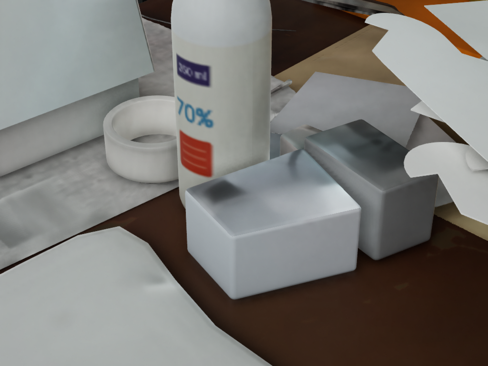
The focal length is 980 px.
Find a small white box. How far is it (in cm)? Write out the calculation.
Position in the image: (239, 223)
Opposite edges: (187, 244), (356, 202)
Size in pixels = √((356 - 187)² + (244 - 202)²) = 174 px
Actual size ≈ 9.7 cm
Depth = focal length × actual size / size in pixels = 980 × 9.7 / 174 = 54.6 cm
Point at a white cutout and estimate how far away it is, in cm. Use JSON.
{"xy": [416, 64], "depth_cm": 48.6}
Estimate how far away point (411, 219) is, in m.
0.536
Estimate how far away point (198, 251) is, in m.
0.533
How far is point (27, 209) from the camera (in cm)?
57.4
